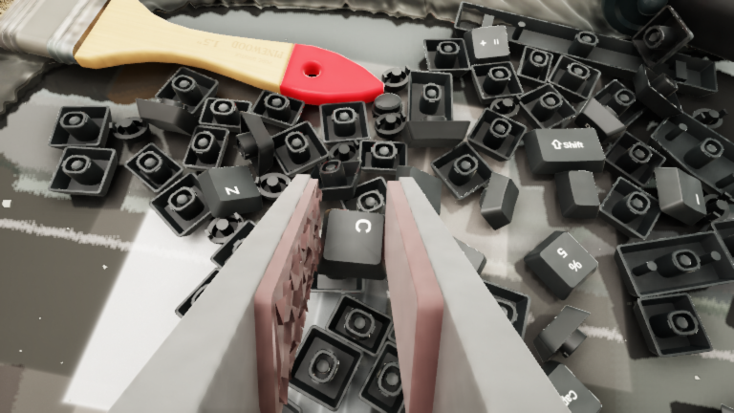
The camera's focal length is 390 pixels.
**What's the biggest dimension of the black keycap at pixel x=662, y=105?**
~2.4 cm

